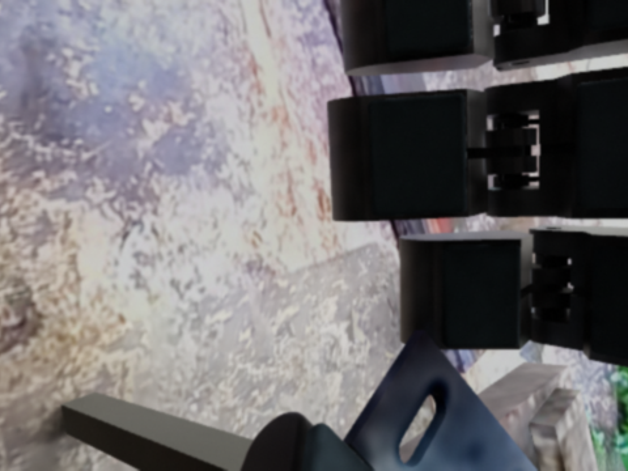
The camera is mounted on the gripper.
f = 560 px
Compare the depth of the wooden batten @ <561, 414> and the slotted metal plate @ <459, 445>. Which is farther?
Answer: wooden batten
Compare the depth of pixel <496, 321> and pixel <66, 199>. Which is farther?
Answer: pixel <66, 199>
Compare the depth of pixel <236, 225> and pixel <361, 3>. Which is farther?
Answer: pixel <236, 225>
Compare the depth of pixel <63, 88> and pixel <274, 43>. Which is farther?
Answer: pixel <274, 43>
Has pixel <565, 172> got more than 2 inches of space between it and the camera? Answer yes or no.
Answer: Yes
